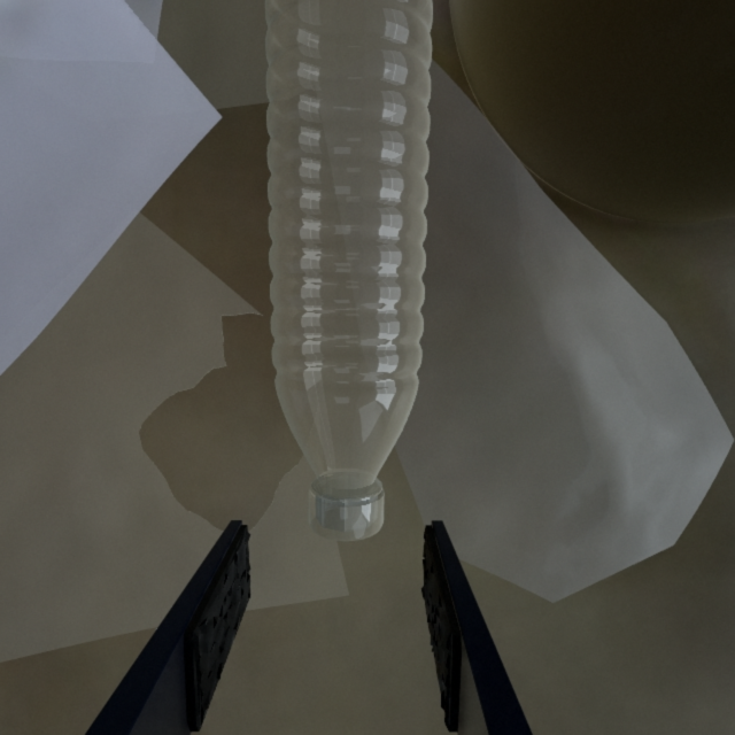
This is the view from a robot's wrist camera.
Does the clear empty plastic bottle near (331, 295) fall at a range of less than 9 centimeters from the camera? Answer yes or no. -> No
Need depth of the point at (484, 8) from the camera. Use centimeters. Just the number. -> 15.7
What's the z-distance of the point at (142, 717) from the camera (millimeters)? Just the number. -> 88
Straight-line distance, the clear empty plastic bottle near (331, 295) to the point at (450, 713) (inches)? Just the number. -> 4.6
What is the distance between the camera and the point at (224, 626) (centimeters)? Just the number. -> 13.1
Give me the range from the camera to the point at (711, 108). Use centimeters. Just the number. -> 11.0
